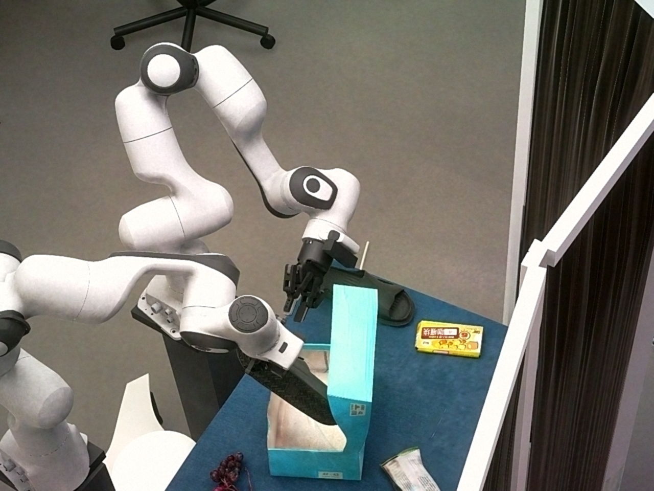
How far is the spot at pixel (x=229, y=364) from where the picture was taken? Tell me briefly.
9.9 feet from the camera.

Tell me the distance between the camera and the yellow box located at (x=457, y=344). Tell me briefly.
Looks like 9.2 feet.

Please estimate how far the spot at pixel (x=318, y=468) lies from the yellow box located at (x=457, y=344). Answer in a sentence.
That's roughly 1.5 feet.

